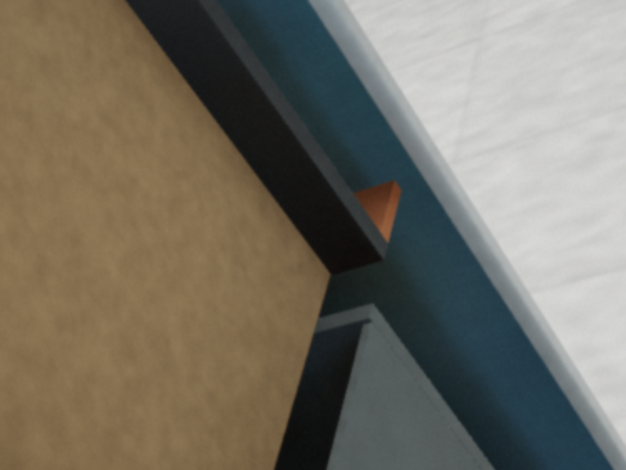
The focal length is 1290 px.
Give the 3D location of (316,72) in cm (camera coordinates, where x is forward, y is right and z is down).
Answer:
(75.8, 0.2, -9.5)

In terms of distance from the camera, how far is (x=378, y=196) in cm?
79.7

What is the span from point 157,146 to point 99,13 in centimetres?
7.2

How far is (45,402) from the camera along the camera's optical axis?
1.780ft

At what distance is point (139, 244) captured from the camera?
0.626 m

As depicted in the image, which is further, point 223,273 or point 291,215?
point 291,215

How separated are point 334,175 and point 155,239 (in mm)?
138

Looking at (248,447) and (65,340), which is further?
(248,447)

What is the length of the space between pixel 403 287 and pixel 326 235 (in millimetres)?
125

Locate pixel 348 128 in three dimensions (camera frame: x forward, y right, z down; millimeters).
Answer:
(781, 21, -65)

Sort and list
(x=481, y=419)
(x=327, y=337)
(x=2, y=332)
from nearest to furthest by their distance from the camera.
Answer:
1. (x=2, y=332)
2. (x=327, y=337)
3. (x=481, y=419)

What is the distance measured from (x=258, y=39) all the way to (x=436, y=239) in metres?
0.178

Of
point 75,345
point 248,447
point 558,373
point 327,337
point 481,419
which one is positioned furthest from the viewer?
point 481,419

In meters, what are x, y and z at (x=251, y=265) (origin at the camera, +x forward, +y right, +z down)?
(0.706, -0.034, 0.017)

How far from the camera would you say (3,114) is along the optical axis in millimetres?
569

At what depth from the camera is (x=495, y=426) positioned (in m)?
0.941

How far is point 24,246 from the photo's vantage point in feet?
1.830

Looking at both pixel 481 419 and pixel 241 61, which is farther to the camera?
pixel 481 419

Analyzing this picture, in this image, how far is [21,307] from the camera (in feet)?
1.792

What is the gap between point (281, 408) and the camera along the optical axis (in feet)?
2.276

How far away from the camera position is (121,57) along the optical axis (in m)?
0.655

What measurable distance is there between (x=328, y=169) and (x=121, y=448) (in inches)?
8.90

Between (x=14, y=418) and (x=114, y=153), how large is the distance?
0.156 m
